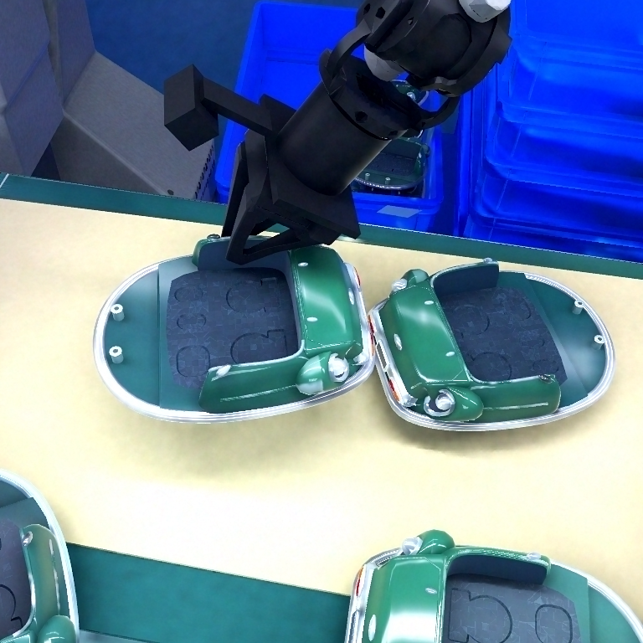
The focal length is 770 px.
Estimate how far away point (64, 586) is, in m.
0.474
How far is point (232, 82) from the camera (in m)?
2.034
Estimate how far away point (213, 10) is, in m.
2.240
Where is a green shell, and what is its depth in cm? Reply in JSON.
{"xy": [276, 330], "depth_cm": 54.2}
